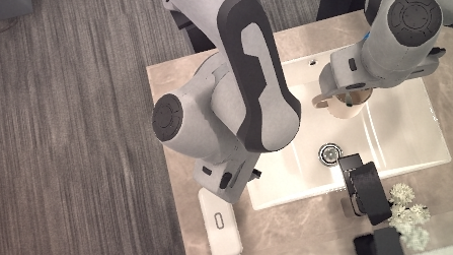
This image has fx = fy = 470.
the black faucet lever_width - 2 inches.
the black faucet lever tip-to-tip length - 4 inches.
